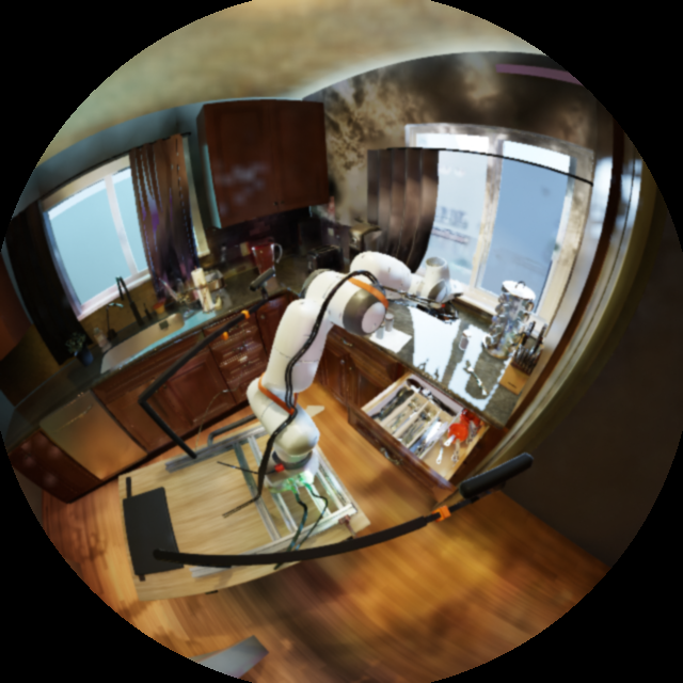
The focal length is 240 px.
The camera depth at the open cutlery drawer at (410, 463) is 0.74 m.
Between the narrow drawer at (245, 361) and the silver spice rack at (506, 330), the distance is 1.64 m.
Seen from the camera, the narrow drawer at (245, 361) lies at a depth of 1.68 m.
The 3D distance between the dark curtain at (394, 174) and the cutlery tray at (458, 408) comes to 1.29 m.
Measured from the camera, the surface at (254, 329) is 1.62 m away.
